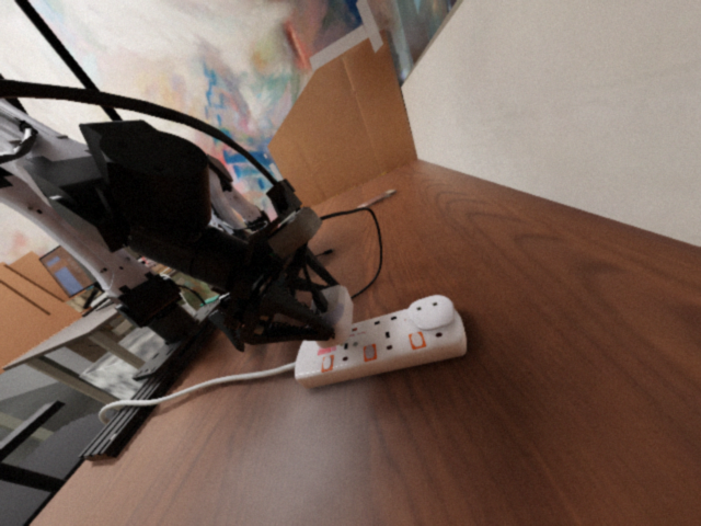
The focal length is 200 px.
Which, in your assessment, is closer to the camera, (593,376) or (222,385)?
(593,376)

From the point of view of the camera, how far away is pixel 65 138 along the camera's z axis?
0.678 ft

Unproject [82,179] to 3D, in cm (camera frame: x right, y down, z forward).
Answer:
(-23.7, -7.4, 17.9)

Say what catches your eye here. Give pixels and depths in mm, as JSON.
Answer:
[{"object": "white power strip", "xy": [389, 332], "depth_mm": 241}]

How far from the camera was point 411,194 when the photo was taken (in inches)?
27.74

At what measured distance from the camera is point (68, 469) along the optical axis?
2.260 ft

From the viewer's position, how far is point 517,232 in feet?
1.064

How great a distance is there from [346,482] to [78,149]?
0.398 metres

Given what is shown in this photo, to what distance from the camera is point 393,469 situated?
0.162 metres

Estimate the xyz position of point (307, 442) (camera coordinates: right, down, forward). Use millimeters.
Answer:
(-44, 181, 205)

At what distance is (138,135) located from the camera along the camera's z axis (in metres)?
0.145

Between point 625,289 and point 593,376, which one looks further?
point 625,289

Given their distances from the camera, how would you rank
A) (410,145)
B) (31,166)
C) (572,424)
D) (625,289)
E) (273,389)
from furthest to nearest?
(410,145) > (273,389) > (625,289) > (31,166) > (572,424)

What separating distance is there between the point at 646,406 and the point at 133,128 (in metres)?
0.405

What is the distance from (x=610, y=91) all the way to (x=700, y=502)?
0.355m

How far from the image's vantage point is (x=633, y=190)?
0.773 feet

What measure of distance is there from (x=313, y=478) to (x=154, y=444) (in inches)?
10.67

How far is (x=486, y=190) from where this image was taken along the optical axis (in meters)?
0.491
